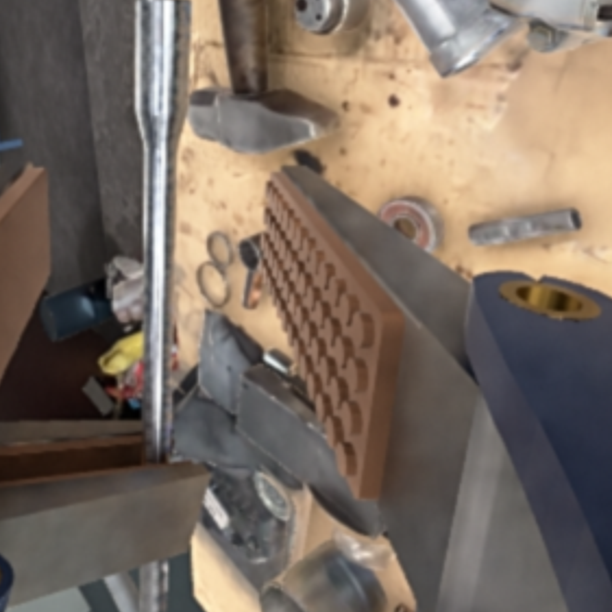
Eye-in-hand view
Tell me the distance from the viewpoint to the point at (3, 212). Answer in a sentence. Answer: It's about 6.5 cm away.
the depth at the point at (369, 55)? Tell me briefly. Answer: Estimated at 35.6 cm.
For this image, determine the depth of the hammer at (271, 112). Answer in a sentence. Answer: The depth is 37.8 cm.
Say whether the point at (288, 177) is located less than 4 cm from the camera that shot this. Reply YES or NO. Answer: NO
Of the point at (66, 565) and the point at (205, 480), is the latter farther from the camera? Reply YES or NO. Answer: YES
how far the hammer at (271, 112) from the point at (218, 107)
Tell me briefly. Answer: Best guess: 5.1 cm.
